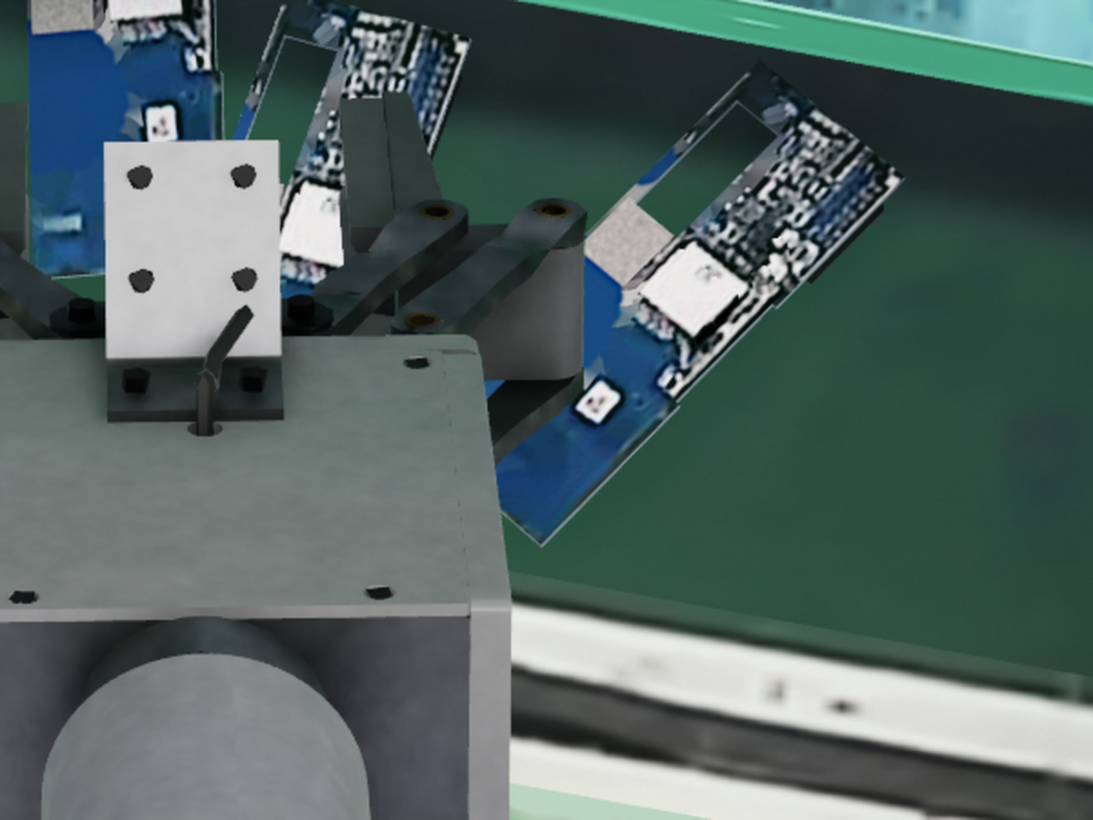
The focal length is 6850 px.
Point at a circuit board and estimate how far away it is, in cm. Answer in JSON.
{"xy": [633, 328], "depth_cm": 126.9}
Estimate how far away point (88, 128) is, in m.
1.278
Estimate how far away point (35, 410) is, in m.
1.049
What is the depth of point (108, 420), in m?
1.045
